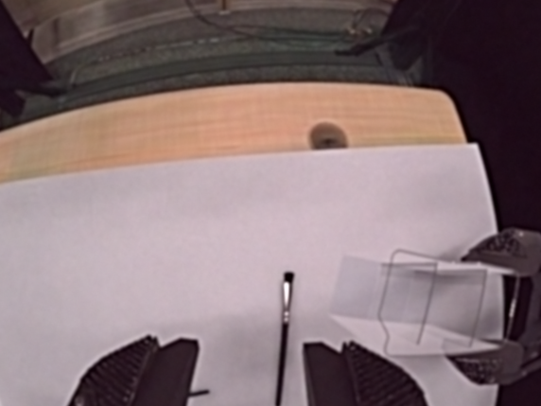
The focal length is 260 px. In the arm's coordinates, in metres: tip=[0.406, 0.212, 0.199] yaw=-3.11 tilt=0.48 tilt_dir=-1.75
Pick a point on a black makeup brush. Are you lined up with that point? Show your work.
Black makeup brush: at (288, 281)
Going straight down, the gripper lands at: (245, 298)
Gap right in the picture ≈ 0.040 m
Gap up in the picture ≈ 0.017 m
Picture right, in the arm's axes = (cos(yaw), sin(yaw)) = (cos(-3.11), sin(-3.11)) = (-1.000, -0.032)
Picture up, in the arm's axes = (-sin(yaw), cos(yaw)) = (0.032, -1.000)
Move = gap right * picture right + gap up * picture up = 0.040 * (-1.000, -0.032) + 0.017 * (0.032, -1.000) = (-0.039, -0.018) m
New position = tip + move = (0.406, 0.212) + (-0.039, -0.018) = (0.367, 0.194) m
Distance to move = sqrt((-0.039)^2 + (-0.018)^2) = 0.043 m
Lined up (within 0.02 m)? 0.043 >= 0.02, so no
